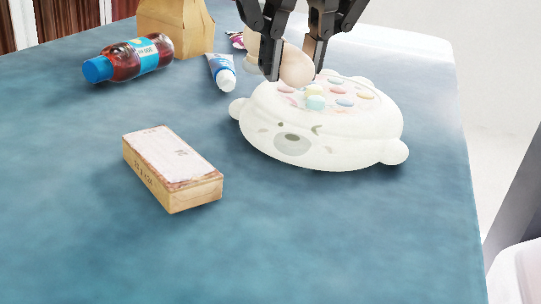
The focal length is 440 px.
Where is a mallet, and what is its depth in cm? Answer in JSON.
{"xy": [296, 72], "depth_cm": 35.3}
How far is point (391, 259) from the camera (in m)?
0.370
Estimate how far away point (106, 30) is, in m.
0.881
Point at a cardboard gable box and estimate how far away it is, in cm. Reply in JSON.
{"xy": [170, 8], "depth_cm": 76.0}
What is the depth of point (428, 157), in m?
0.539
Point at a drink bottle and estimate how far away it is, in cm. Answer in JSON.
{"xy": [137, 58], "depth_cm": 63.6}
